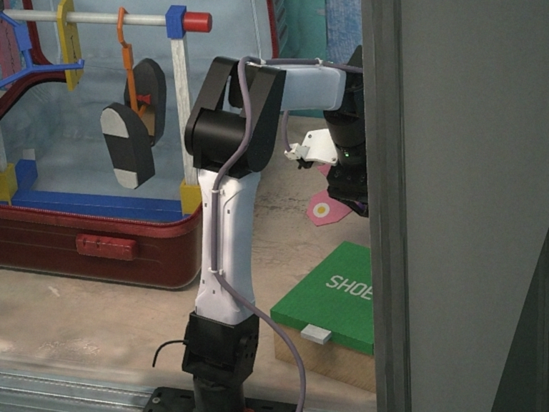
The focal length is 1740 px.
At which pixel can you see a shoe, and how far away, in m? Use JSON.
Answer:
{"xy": [134, 147], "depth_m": 2.430}

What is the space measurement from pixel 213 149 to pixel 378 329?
436 millimetres

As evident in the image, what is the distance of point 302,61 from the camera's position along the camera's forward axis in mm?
2178

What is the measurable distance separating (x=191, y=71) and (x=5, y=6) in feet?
1.274

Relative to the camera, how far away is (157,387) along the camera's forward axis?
2283 mm

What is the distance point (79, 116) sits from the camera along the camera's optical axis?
282.8 cm

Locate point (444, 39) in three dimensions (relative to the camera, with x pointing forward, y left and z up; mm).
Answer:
(1763, -173, 168)

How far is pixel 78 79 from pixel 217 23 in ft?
1.079

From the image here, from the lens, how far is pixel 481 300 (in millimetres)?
2167

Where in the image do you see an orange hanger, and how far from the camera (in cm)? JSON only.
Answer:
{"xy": [129, 51], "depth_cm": 243.0}

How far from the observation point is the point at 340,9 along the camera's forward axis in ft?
9.118

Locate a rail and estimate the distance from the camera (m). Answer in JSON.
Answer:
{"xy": [205, 26], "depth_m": 2.374}

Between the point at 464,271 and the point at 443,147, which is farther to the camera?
the point at 464,271

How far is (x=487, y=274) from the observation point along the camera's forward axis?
219.0 centimetres

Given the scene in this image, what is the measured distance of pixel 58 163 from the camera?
9.116 feet

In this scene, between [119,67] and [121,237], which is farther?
[119,67]

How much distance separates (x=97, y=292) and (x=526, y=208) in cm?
62.1

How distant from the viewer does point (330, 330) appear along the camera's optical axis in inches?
87.63

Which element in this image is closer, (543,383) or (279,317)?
(279,317)

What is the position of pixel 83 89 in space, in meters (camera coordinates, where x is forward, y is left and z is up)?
(2.799, 0.308, 0.188)
